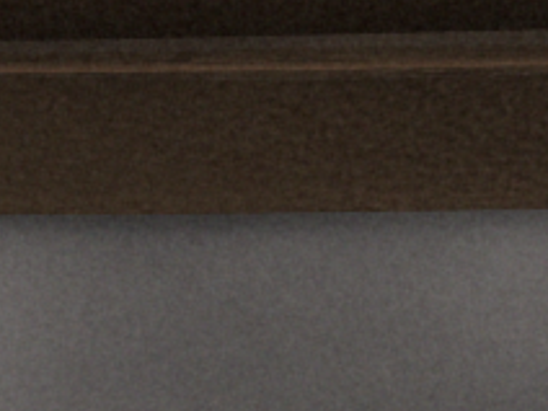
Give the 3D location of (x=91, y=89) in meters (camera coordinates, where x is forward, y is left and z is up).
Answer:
(0.235, 0.038, 0.024)

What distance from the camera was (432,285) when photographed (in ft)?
0.90

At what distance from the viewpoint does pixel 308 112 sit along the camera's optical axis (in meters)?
0.24

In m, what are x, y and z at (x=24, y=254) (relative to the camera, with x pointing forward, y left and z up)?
(0.267, 0.060, -0.012)

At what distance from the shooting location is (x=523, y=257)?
0.27 meters

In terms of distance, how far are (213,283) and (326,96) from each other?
0.06 meters

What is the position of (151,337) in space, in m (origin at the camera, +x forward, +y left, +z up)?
(0.277, 0.030, -0.032)

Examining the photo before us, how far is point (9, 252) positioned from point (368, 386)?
0.309 ft

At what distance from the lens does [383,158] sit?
249mm

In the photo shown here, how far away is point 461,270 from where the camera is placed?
27.4cm

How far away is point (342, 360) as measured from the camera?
0.924 feet

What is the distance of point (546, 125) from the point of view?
0.25m

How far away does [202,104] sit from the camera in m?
0.24

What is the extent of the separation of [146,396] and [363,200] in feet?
0.25

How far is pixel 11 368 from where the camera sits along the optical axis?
27.8 centimetres
